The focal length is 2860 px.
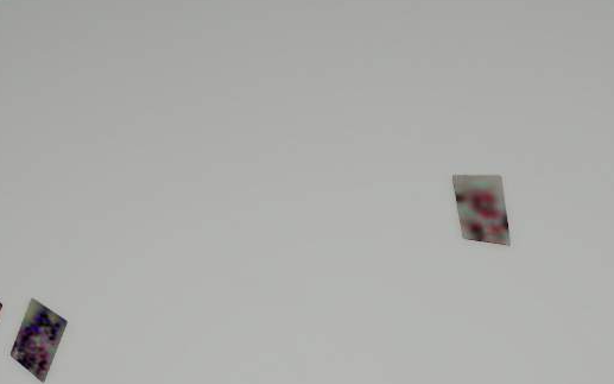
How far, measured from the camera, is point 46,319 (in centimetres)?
238.8

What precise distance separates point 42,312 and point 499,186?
1.533ft

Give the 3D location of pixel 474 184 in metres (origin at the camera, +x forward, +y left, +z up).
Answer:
(2.607, -0.153, 0.006)

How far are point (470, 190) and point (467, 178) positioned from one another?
1.4cm

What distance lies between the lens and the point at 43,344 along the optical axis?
7.775 ft

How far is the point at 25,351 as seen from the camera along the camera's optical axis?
92.94 inches

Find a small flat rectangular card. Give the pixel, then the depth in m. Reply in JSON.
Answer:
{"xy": [469, 194], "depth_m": 2.597}

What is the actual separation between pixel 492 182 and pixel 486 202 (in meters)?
0.027

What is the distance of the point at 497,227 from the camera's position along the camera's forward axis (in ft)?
8.461

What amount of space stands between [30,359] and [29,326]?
3.5cm

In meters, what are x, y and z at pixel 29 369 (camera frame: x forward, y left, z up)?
(2.350, 0.229, -0.146)

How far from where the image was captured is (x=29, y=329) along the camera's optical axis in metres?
2.376

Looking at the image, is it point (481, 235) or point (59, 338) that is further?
point (481, 235)

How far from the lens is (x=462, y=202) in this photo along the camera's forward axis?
2589mm

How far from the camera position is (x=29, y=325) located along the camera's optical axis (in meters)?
2.379

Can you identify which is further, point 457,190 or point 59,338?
point 457,190

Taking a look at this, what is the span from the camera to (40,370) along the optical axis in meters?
2.352
